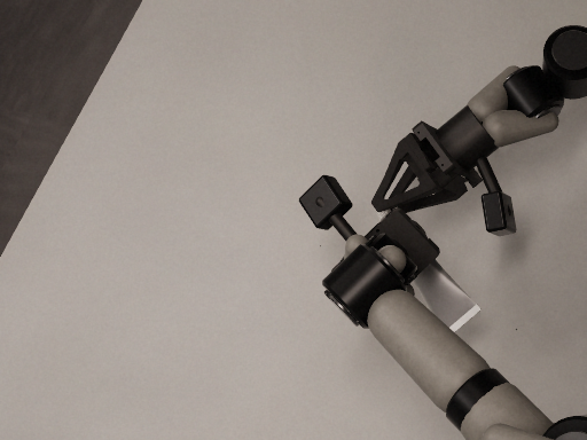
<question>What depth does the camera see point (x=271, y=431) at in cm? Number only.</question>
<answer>209</answer>
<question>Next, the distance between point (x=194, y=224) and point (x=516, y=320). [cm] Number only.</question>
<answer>39</answer>
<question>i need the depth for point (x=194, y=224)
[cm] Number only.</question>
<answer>225</answer>
